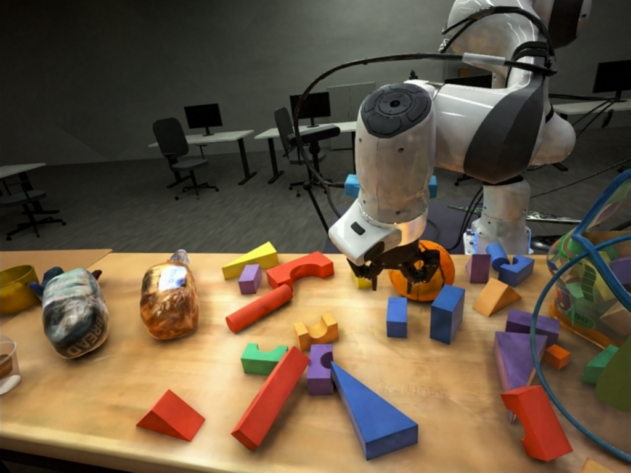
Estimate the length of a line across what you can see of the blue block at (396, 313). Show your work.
Physical span ~ 8.1 cm
Edges: (396, 297), (396, 338)
Span in pixels = 338 - 297 = 41 px
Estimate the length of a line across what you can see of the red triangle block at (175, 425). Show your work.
Physical span ~ 7.9 cm
Edges: (151, 406), (192, 440)
Span in pixels = sqrt((192 - 151)**2 + (440 - 406)**2) = 53 px
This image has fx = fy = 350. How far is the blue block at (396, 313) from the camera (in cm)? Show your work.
Depth = focal length * physical span / span in pixels = 350 * 8.1 / 41 = 69.1 cm
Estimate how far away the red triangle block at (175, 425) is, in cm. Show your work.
Depth = focal length * physical span / span in pixels = 350 * 7.9 / 53 = 52.2 cm
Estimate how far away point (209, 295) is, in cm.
84.8
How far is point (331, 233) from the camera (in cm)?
45.1
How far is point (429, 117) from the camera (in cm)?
32.9
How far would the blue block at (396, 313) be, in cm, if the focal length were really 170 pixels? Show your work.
Depth = focal length * physical span / span in pixels = 170 * 8.1 / 41 = 33.6 cm
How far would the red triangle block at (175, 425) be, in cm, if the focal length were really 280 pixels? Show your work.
Depth = focal length * physical span / span in pixels = 280 * 7.9 / 53 = 41.7 cm
